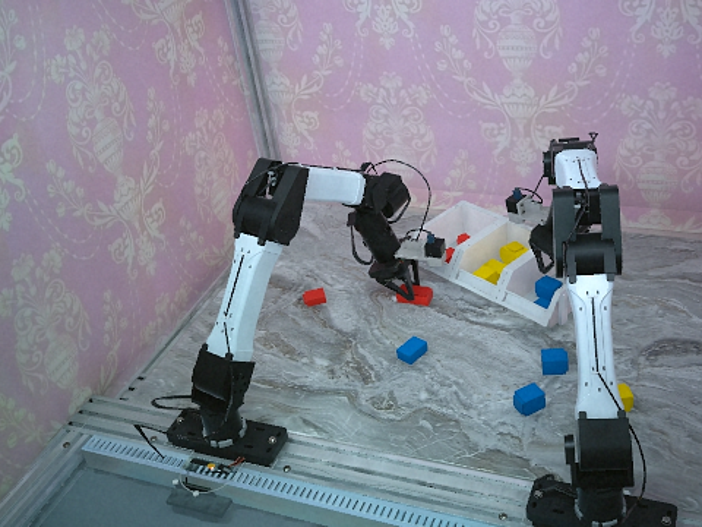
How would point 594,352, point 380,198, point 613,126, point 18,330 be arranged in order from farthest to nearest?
point 613,126, point 380,198, point 18,330, point 594,352

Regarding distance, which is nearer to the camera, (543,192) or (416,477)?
(416,477)

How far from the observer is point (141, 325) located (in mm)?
1771

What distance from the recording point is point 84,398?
163.8 cm

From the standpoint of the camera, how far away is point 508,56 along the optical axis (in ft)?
5.798

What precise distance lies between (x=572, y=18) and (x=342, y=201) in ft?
1.859

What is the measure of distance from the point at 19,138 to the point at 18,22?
0.580ft

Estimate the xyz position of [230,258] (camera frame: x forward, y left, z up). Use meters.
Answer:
(2.046, 0.272, 0.012)

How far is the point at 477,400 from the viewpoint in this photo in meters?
1.498

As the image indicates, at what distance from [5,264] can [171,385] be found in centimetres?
37.4

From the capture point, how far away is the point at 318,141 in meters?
2.066

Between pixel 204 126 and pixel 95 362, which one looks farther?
pixel 204 126

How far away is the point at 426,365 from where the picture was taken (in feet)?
5.215

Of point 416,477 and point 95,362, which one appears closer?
point 416,477

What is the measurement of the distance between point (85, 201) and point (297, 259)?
1.630 ft

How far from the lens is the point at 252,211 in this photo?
1.418 meters

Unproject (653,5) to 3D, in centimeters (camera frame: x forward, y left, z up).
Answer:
(160.0, -54.2, 46.3)

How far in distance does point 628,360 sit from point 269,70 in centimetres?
100.8

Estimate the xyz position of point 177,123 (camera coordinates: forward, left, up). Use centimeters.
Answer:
(180.9, 34.5, 27.8)

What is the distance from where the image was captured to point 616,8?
1629 mm

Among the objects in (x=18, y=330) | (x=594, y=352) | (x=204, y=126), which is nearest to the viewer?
(x=594, y=352)

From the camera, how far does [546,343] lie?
1591 millimetres

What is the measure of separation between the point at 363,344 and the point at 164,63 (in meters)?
0.663
